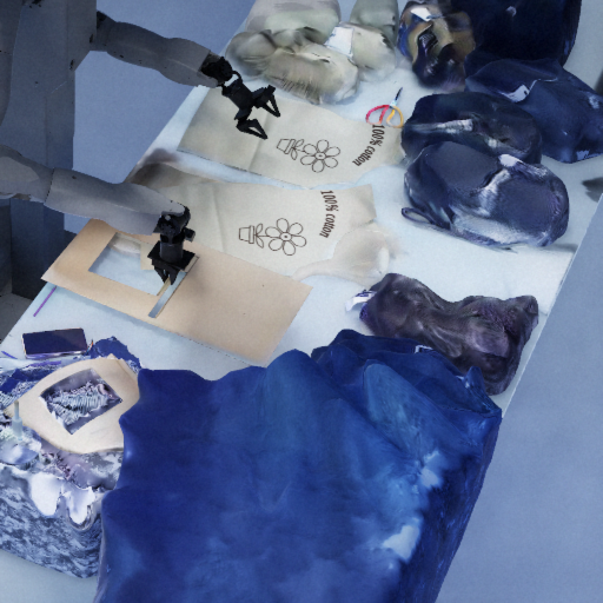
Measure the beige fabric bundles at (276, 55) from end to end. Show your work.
Physical size ≈ 41.1 cm
Opposite edges: (232, 38), (359, 87)
Apparent size = √((359 - 232)² + (87 - 38)²) = 136 px
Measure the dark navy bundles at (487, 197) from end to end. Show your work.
Physical size ≈ 46.4 cm
Opposite edges: (404, 179), (568, 216)
Apparent size = √((568 - 404)² + (216 - 179)²) = 168 px
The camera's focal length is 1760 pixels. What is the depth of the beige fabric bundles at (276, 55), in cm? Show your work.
Depth = focal length · physical size / apparent size = 1760 · 41.1 / 136 = 531.9 cm
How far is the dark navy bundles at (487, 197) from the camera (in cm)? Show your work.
Depth = focal length · physical size / apparent size = 1760 · 46.4 / 168 = 486.1 cm
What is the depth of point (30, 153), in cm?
477.6
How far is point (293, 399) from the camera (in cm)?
392.0
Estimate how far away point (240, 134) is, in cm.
503.7
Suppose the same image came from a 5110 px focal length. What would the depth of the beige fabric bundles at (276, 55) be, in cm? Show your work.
Depth = focal length · physical size / apparent size = 5110 · 41.1 / 136 = 1544.3 cm
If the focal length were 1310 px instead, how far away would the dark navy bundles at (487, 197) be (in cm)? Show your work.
Depth = focal length · physical size / apparent size = 1310 · 46.4 / 168 = 361.8 cm
